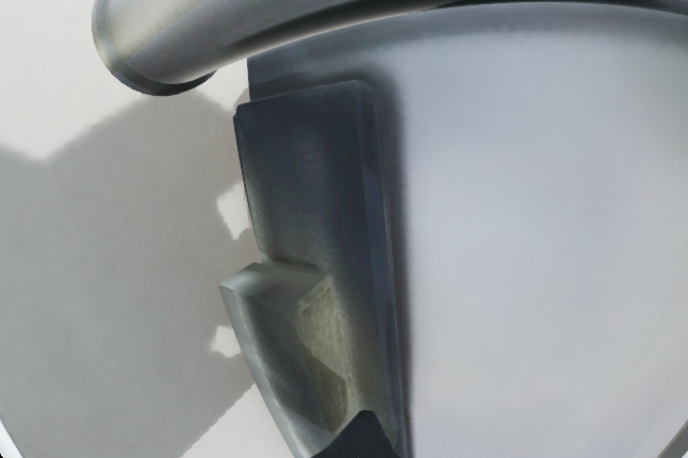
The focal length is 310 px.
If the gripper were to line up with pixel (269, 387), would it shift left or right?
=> left
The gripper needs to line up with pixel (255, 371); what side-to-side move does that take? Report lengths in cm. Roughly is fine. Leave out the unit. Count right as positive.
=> -4
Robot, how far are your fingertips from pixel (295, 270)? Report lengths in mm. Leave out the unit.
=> 54
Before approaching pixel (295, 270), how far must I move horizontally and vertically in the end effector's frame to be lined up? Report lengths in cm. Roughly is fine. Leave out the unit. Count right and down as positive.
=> (-2, -5)
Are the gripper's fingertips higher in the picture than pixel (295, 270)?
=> no
